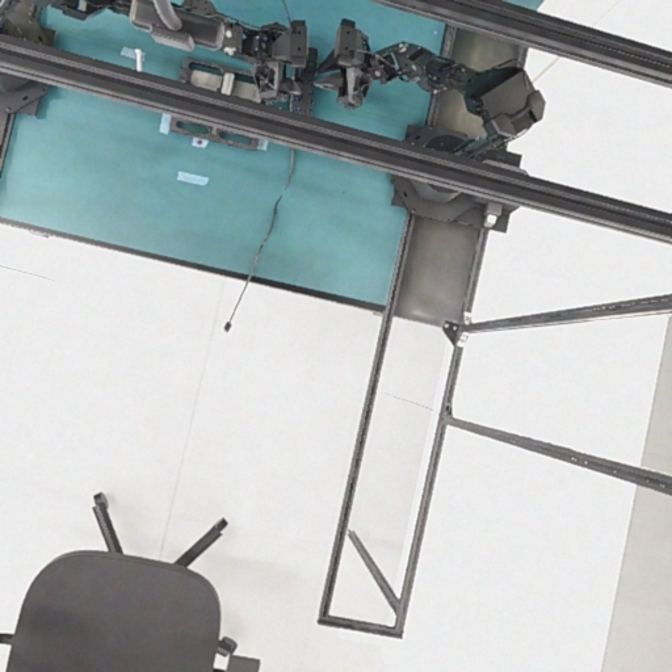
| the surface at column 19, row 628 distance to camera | 5.5 ft |
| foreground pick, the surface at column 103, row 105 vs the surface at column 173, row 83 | the surface at column 173, row 83 |
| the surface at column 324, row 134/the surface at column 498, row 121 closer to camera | the surface at column 324, row 134 |
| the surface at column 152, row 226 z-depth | 4.9 ft |
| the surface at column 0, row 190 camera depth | 4.8 ft |
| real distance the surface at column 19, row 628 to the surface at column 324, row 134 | 5.3 ft |
